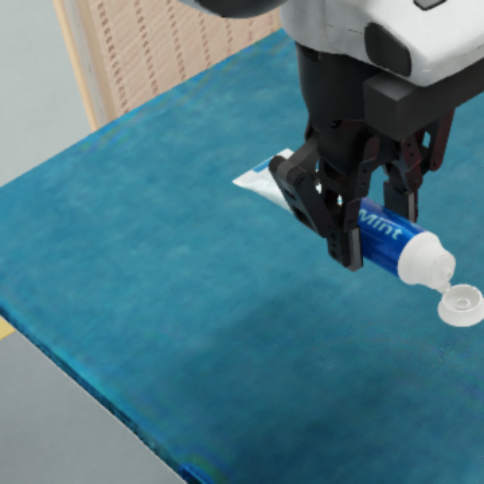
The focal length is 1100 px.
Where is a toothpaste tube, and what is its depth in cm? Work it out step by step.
Pixel: (390, 230)
Opposite edges: (404, 282), (438, 239)
Span in pixels = √((438 − 404)² + (282 − 239)²) = 55 px
True span ≈ 3.4 cm
Depth = focal length × true span / span in pixels = 1100 × 3.4 / 55 = 68.0 cm
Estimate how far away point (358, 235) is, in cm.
68.8
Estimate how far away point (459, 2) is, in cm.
55.5
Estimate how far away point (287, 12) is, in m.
0.59
